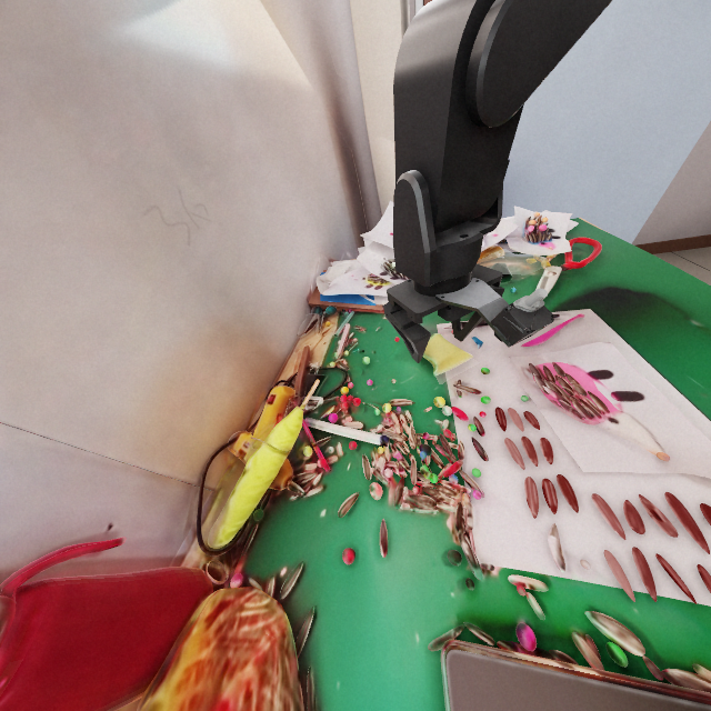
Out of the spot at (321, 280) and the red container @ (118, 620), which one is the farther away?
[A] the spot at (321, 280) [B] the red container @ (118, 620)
[A]
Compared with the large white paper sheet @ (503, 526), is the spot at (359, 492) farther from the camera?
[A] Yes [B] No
[A]
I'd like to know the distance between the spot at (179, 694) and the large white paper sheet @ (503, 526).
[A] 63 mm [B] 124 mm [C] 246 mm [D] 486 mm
[C]
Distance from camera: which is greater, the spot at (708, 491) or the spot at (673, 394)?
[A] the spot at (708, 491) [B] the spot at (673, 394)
[B]
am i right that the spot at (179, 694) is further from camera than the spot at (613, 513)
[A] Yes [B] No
[B]
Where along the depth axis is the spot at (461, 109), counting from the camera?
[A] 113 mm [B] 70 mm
[A]
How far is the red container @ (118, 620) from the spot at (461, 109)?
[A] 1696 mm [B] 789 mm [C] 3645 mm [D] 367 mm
[D]
